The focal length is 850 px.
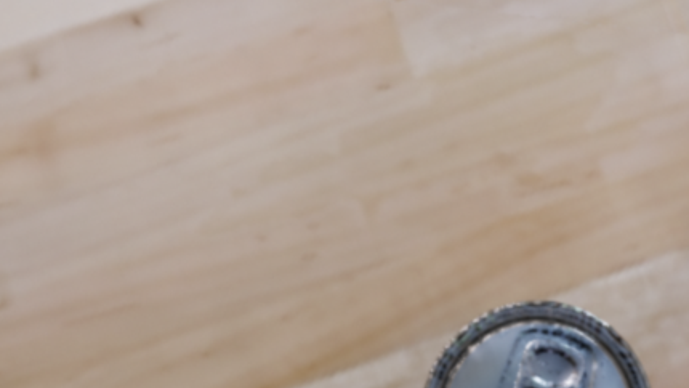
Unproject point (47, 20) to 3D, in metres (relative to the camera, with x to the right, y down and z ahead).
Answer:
(-0.116, -0.070, 0.378)

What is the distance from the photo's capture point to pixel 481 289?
1.049 ft

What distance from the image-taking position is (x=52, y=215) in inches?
14.16

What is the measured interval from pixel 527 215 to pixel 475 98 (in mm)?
52

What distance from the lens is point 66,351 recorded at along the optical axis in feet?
1.139

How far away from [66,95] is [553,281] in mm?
207

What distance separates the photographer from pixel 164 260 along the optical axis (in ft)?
1.139

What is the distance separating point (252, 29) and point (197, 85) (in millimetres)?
31

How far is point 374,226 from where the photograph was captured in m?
0.333

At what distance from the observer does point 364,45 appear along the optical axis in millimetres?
349

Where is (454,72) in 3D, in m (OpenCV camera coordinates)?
(0.045, -0.048, 0.339)

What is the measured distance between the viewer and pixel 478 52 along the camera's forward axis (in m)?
0.339

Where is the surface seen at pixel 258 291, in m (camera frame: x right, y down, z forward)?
(-0.031, 0.037, 0.337)

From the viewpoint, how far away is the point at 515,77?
0.334 m

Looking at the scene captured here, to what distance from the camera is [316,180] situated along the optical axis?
0.342 metres
